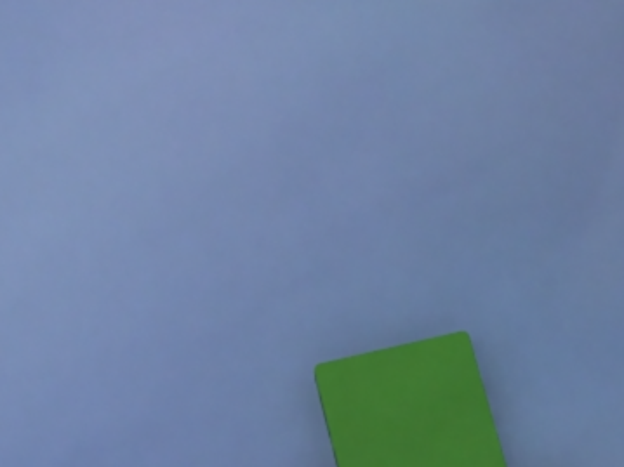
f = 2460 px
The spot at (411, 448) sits 0.393 m from the camera.
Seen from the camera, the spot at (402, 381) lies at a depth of 0.399 m.
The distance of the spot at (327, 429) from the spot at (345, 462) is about 0.009 m.
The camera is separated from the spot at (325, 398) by 0.398 m.
